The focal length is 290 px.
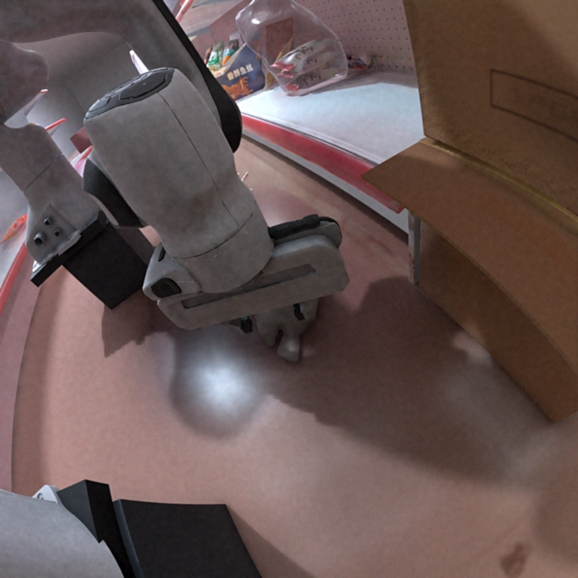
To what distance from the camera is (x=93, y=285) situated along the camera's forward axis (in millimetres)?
523

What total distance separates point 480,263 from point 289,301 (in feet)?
0.645

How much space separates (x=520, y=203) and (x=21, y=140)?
66.0 centimetres

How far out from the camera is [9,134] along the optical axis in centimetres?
27.7

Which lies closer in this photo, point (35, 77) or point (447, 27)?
point (447, 27)

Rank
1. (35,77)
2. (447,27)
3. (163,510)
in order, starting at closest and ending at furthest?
(447,27), (163,510), (35,77)

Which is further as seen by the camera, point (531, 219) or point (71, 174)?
point (71, 174)

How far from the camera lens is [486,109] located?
13.3 cm

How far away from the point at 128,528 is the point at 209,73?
39.8 centimetres

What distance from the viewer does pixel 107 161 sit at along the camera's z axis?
14.9 centimetres

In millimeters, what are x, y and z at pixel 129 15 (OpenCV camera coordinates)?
(-137, -235, 144)

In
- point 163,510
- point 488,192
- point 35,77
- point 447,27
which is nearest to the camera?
point 447,27

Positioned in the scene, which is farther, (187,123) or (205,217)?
(205,217)

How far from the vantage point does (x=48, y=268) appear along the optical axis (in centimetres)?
43.2

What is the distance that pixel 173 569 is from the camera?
0.137m

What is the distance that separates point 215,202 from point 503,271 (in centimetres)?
18.4

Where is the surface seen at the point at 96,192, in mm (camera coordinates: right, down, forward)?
(-154, -77, 189)

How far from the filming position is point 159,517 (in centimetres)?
17.4

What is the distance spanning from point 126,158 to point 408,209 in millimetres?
181

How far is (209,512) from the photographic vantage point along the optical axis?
0.238m

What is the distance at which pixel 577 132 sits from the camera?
0.278ft

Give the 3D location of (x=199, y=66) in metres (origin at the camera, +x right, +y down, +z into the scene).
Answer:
(-0.087, -0.216, 0.217)

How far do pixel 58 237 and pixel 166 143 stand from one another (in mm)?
465
